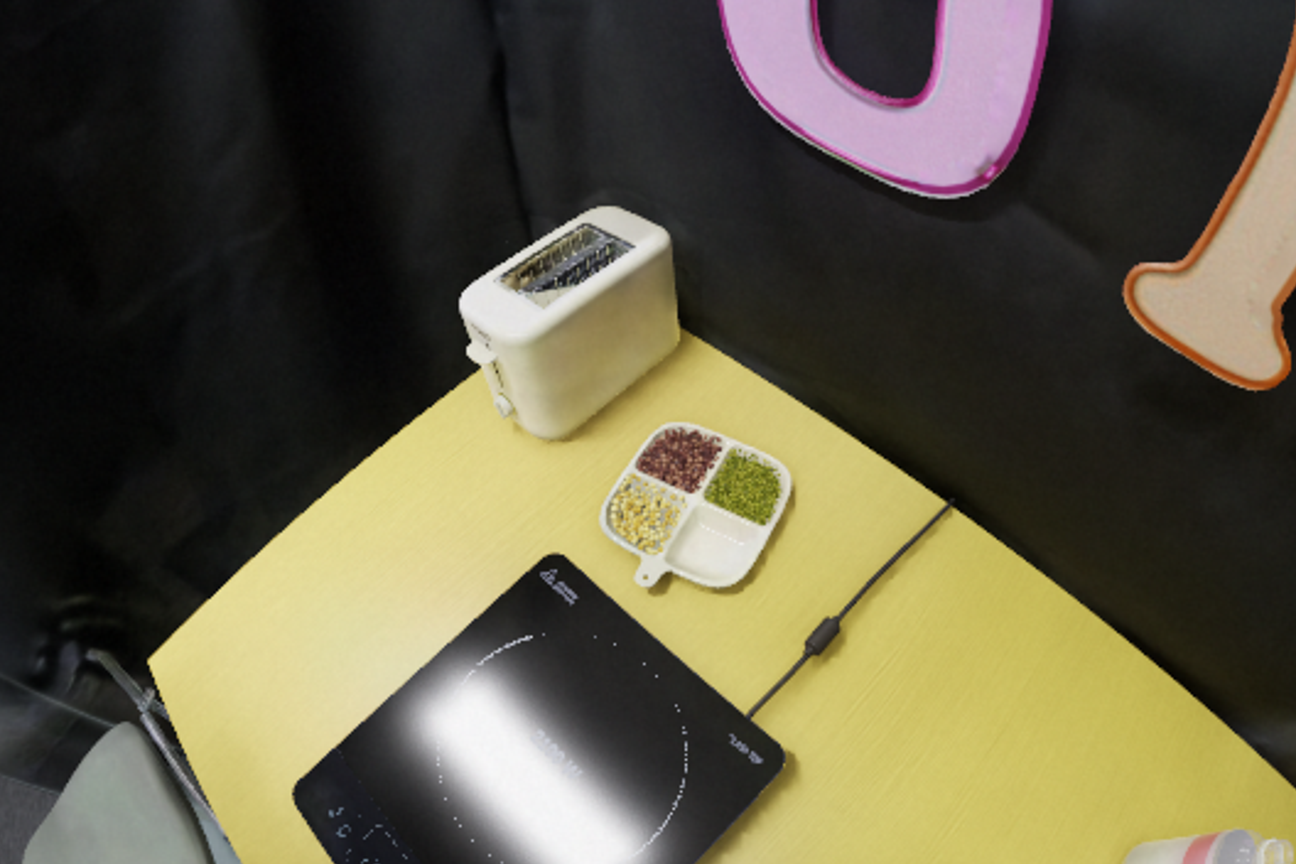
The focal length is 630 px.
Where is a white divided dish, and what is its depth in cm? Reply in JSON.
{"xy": [722, 558], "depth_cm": 61.7}
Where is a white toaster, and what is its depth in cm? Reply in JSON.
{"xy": [578, 293], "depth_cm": 59.8}
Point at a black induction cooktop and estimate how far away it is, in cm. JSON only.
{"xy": [624, 776], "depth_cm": 46.3}
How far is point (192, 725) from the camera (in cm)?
54.1
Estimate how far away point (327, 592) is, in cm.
62.6
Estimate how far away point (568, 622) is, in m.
0.54
